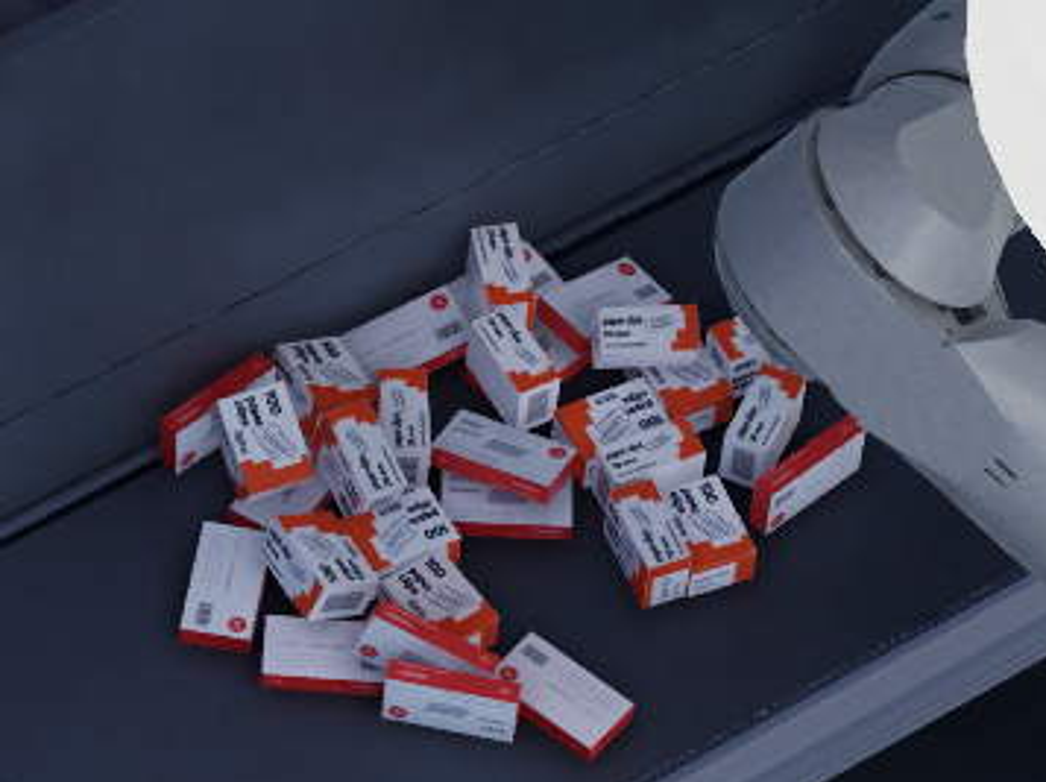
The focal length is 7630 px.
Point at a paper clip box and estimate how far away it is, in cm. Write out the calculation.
Position in the image: (297, 549)
Edges: (285, 515), (351, 615)
Size in pixels = √((351 - 285)² + (615 - 515)²) = 120 px
Real size ≈ 6.1 cm
Distance from the camera = focal length · real size / size in pixels = 7630 · 6.1 / 120 = 387.9 cm
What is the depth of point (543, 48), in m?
3.89
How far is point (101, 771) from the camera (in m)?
3.82
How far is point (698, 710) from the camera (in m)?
3.88
